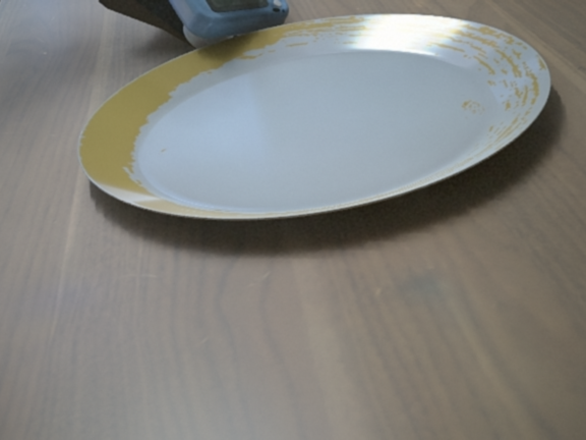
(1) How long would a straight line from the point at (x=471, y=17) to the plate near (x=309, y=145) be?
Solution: The point at (x=471, y=17) and the plate near (x=309, y=145) sit about 20.0cm from each other.
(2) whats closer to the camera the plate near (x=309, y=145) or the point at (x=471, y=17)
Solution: Of the point at (x=471, y=17) and the plate near (x=309, y=145), the one nearer the lens is the plate near (x=309, y=145).
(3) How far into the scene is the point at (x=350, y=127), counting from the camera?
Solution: Seen from the camera, the point at (x=350, y=127) lies at a depth of 51.0cm.
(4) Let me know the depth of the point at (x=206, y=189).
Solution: The camera's distance to the point at (x=206, y=189) comes out to 47.4cm.
